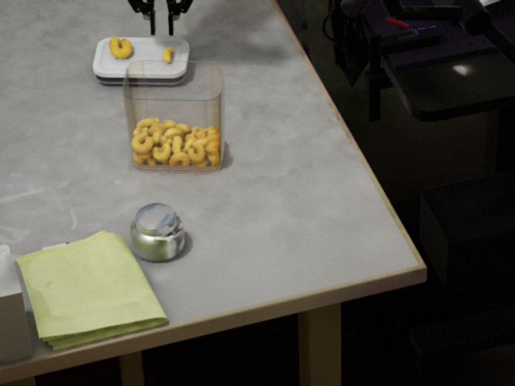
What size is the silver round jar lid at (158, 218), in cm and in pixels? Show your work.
True span ~ 6.0 cm
Edge pixels: (136, 221), (175, 216)
Span in the image = sqrt((175 - 136)**2 + (221 - 216)**2) = 39 px
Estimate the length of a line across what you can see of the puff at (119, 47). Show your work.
True span ~ 3.7 cm
Edge pixels: (109, 47), (131, 47)
Span in the image = 131 - 109 = 22 px
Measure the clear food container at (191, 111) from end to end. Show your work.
True span ~ 18.0 cm
Edge pixels: (173, 60), (173, 172)
Span in the image = 172 - 60 = 112 px
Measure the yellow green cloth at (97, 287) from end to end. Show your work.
True span ~ 17.5 cm
Edge pixels: (31, 306), (143, 274)
Span in the image = sqrt((143 - 31)**2 + (306 - 274)**2) = 116 px
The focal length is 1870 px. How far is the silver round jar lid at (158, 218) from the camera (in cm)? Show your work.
Depth = focal length * true span / span in the image = 1870 * 6.0 / 39 = 287.7 cm
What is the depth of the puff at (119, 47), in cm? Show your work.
Depth = focal length * true span / span in the image = 1870 * 3.7 / 22 = 314.5 cm
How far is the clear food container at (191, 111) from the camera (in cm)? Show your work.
Depth = focal length * true span / span in the image = 1870 * 18.0 / 112 = 300.5 cm
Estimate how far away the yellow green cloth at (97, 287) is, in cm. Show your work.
Depth = focal length * true span / span in the image = 1870 * 17.5 / 116 = 282.1 cm
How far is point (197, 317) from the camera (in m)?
2.752
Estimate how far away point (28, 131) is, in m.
3.106
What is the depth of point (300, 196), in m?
2.955
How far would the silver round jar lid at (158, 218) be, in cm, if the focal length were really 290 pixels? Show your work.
Depth = focal length * true span / span in the image = 290 * 6.0 / 39 = 44.6 cm
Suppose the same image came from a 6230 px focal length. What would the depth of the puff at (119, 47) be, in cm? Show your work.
Depth = focal length * true span / span in the image = 6230 * 3.7 / 22 = 1047.8 cm
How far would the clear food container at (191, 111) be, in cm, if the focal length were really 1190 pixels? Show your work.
Depth = focal length * true span / span in the image = 1190 * 18.0 / 112 = 191.2 cm
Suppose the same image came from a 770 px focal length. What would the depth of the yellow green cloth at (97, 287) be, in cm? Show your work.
Depth = focal length * true span / span in the image = 770 * 17.5 / 116 = 116.2 cm
